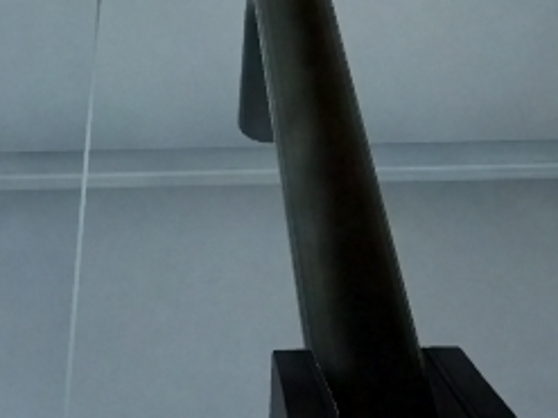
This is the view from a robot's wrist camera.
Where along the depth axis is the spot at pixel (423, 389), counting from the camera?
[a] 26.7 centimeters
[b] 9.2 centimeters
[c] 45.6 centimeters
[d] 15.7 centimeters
d
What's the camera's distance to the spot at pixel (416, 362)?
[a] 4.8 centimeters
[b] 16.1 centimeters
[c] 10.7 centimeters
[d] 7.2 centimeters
b
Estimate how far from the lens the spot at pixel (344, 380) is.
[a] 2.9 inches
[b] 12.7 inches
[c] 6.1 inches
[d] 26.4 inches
c
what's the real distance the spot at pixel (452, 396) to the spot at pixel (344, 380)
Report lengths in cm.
1.7 centimeters
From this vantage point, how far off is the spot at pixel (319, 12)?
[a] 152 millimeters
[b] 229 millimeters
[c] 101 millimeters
b
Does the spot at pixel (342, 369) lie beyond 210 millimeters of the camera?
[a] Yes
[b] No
b
